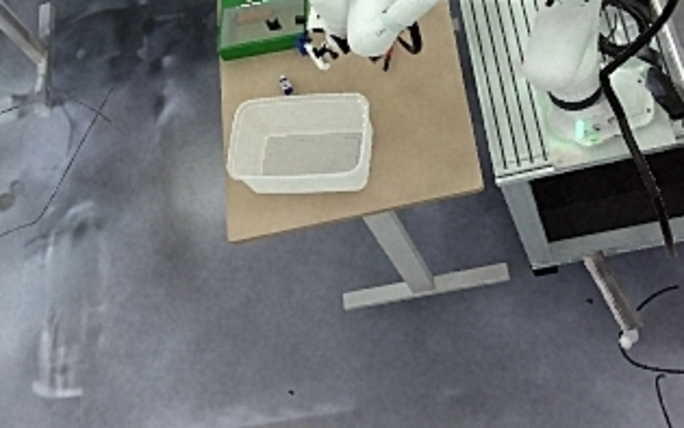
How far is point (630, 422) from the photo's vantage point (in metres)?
2.779

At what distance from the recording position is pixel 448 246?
3126mm

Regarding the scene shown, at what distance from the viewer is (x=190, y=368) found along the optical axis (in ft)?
10.508

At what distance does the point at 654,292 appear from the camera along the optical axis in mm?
2900

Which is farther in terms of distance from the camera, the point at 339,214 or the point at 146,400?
the point at 146,400

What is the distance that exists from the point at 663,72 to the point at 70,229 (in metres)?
2.157

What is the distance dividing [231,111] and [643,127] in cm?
96.4

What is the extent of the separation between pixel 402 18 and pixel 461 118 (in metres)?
0.422

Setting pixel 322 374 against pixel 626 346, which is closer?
pixel 626 346

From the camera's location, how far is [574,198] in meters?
2.665

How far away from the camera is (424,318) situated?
305.4cm

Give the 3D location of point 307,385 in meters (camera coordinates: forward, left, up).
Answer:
(3.069, 0.109, -0.523)

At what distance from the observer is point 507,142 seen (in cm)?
238.3

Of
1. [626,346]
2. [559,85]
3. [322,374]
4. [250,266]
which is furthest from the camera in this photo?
[250,266]

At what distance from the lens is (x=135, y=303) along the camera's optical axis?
3.359 metres

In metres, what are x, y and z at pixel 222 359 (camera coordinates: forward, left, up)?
(3.183, 0.384, -0.466)

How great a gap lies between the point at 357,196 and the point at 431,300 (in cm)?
88.7

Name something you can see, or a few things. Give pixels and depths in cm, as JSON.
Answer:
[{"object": "white storage bin", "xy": [281, 146], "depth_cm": 238.2}]
